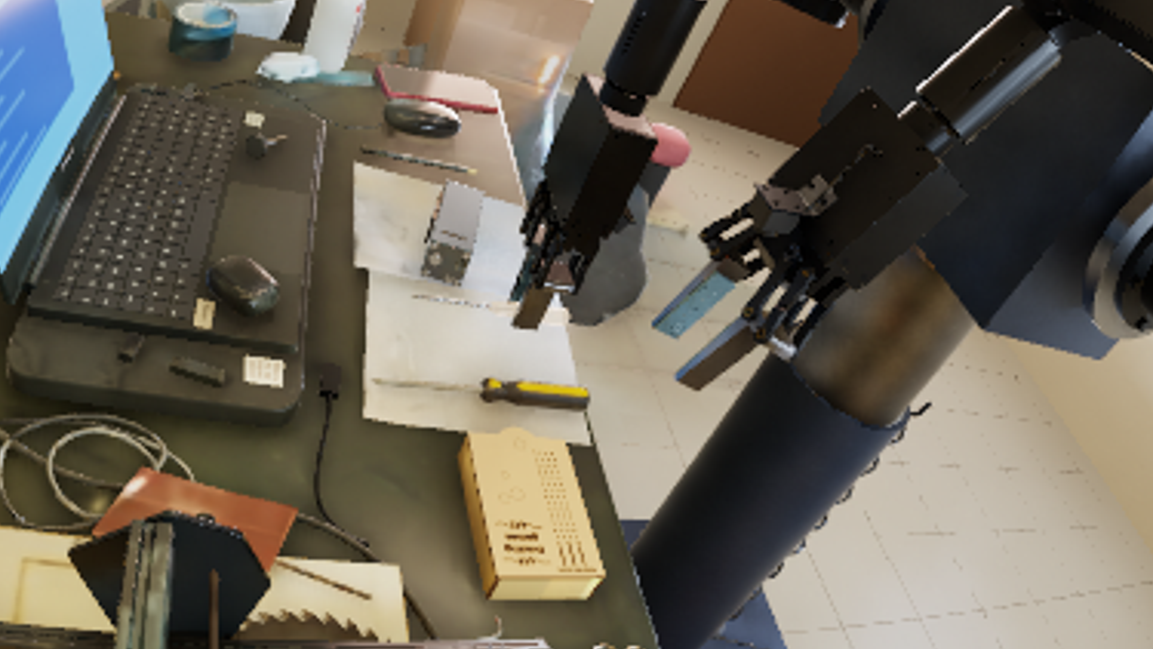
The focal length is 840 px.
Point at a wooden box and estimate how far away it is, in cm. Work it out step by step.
Pixel: (551, 542)
Edge pixels: (470, 525), (584, 502)
Size in pixels = √((584 − 470)² + (525 − 502)²) = 116 px
True size ≈ 9.0 cm
Distance from the camera = focal length × true size ÷ size in pixels = 840 × 9.0 ÷ 116 = 65.2 cm
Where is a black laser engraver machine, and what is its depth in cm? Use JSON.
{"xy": [189, 625], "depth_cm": 39.2}
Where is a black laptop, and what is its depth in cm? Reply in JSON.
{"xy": [103, 253], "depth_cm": 57.1}
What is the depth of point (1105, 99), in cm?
50.8
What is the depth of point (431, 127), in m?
0.965
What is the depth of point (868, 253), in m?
0.495
